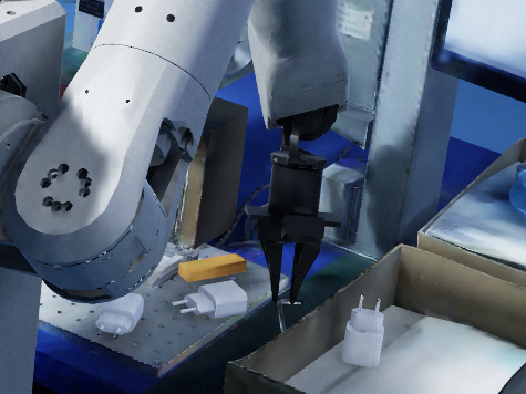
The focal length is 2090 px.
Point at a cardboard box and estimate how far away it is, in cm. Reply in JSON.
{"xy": [430, 275], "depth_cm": 237.2}
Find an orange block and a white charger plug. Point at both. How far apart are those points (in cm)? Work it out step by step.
Orange block: at (205, 269), depth ≈ 239.0 cm
White charger plug: at (208, 302), depth ≈ 230.5 cm
Difference across the image ≈ 3.2 cm
Depth difference = 239.0 - 230.5 = 8.5 cm
Distance = √(difference across the image² + depth difference²) = √(3.2² + 8.5²) = 9.1 cm
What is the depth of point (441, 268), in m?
2.36
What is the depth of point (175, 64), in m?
1.76
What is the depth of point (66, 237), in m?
1.69
